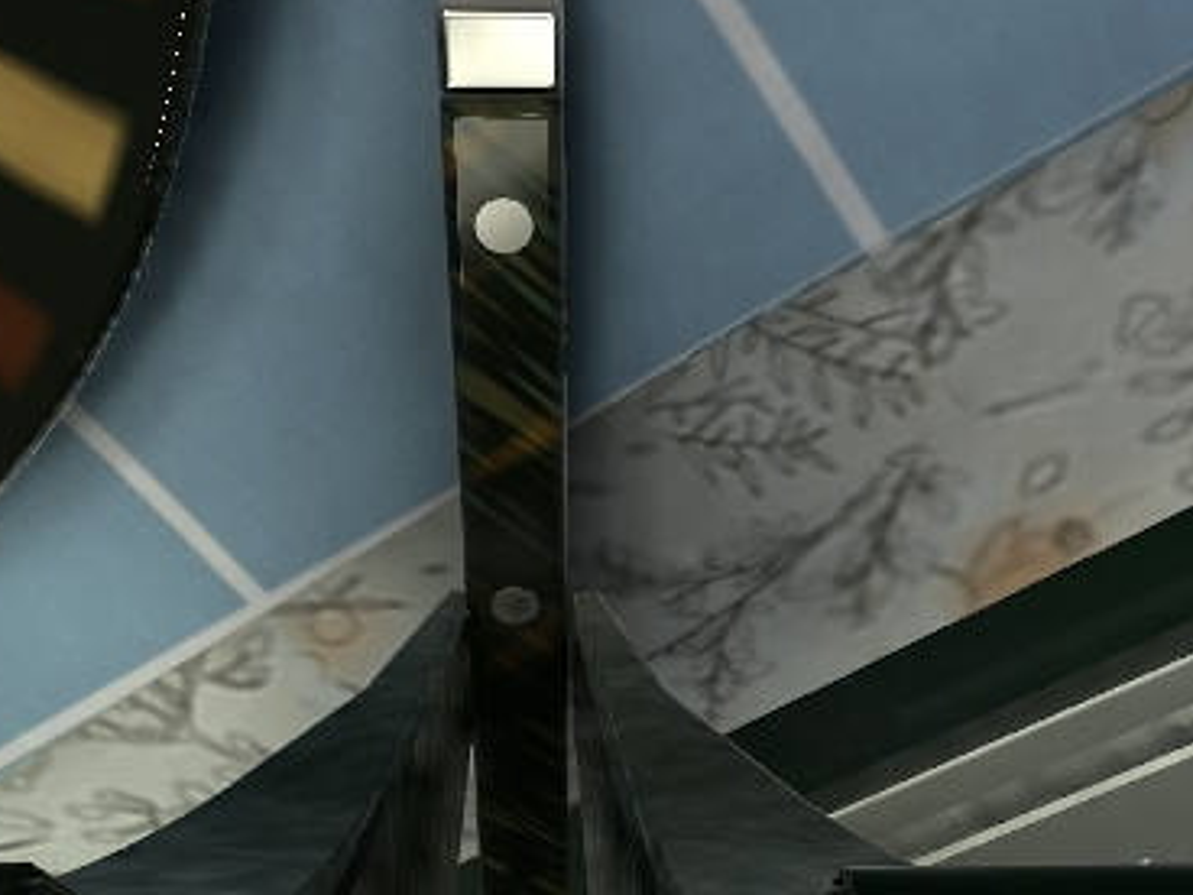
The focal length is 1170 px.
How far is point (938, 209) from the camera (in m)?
0.12
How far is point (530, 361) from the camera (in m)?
0.12
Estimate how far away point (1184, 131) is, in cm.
12.2
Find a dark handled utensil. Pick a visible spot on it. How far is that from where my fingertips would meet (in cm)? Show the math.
Where the fingertips would meet: pixel (516, 575), depth ≈ 13.9 cm
Dark handled utensil: pixel (526, 653), depth ≈ 13.7 cm
Ahead = object depth - fingertip depth = 13.7 - 13.9 = -0.2 cm
Right of the fingertips ≈ 0.1 cm
Down from the fingertips ≈ 0.9 cm
Straight-line distance = √(ahead² + right² + down²) = √((-0.2)² + 0.1² + 0.9²) = 0.9 cm
